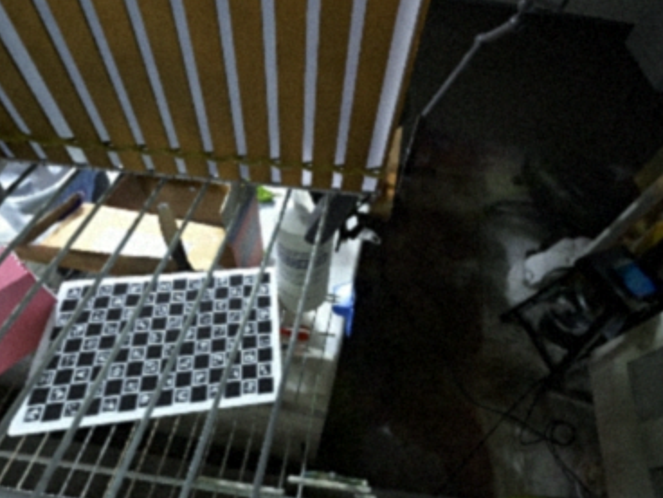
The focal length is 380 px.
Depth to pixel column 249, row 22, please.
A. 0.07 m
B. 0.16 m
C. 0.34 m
B
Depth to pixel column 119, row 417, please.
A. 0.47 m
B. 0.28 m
A
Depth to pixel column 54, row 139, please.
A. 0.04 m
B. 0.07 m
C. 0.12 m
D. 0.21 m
D
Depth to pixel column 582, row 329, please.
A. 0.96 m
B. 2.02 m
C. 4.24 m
B
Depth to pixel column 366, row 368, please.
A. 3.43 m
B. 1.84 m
B
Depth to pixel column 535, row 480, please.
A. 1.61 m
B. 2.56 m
A
